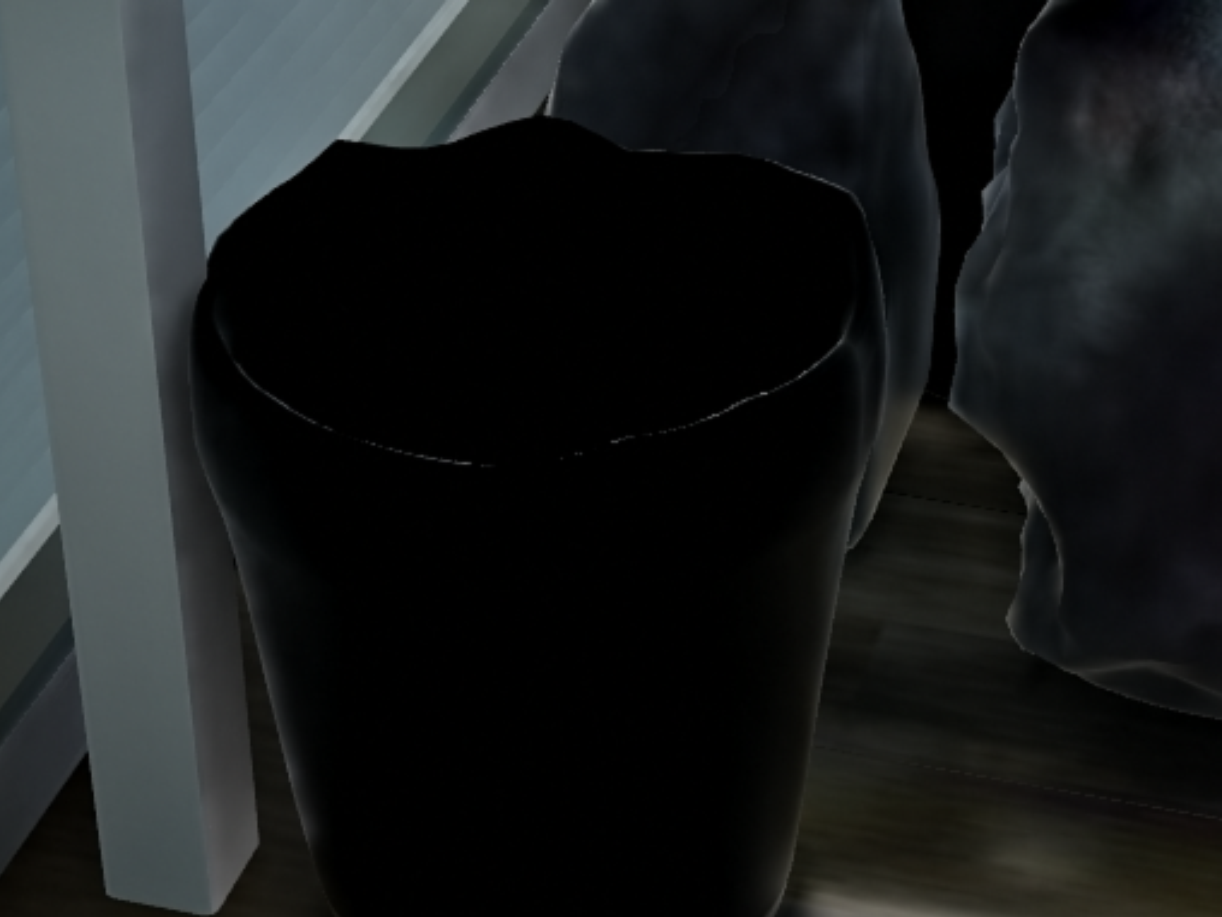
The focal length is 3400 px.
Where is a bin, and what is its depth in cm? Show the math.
Location: (645, 388)
Edges: (219, 506), (831, 622)
Size in pixels = √((831 - 219)² + (622 - 506)²) = 623 px
Actual size ≈ 22.8 cm
Distance from the camera = focal length × actual size / size in pixels = 3400 × 22.8 / 623 = 124.4 cm
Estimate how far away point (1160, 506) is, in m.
1.369
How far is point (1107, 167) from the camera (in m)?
1.309
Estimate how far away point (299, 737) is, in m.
1.268
